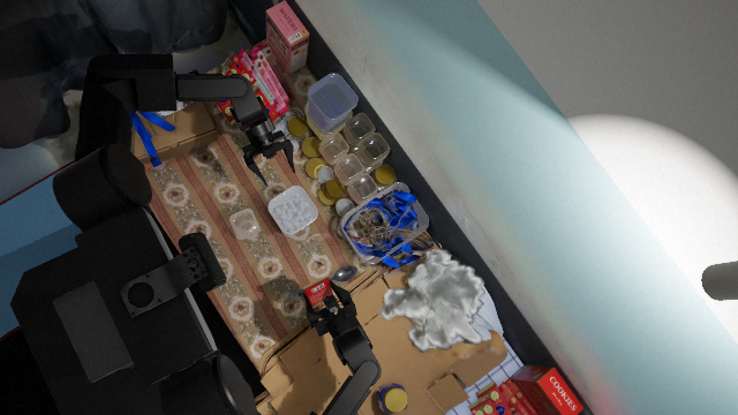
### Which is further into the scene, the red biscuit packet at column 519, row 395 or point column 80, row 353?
red biscuit packet at column 519, row 395

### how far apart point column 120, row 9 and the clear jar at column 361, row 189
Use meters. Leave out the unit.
0.79

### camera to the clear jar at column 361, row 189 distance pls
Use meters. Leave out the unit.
1.61

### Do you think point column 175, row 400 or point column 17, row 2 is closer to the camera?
point column 175, row 400

